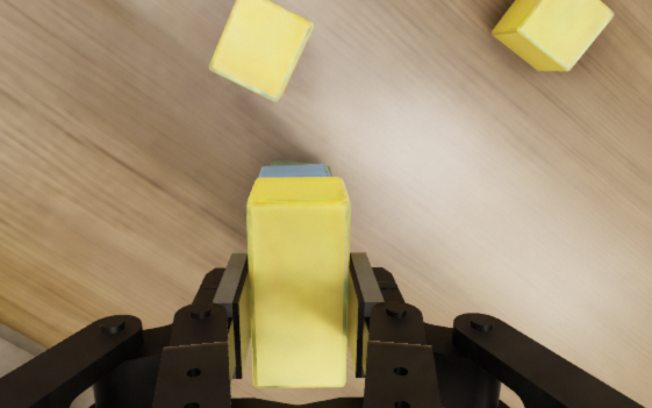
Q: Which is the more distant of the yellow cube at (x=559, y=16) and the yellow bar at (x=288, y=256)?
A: The yellow cube.
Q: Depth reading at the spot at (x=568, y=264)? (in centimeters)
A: 26.9 cm.
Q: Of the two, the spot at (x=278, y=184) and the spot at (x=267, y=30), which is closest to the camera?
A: The spot at (x=278, y=184).
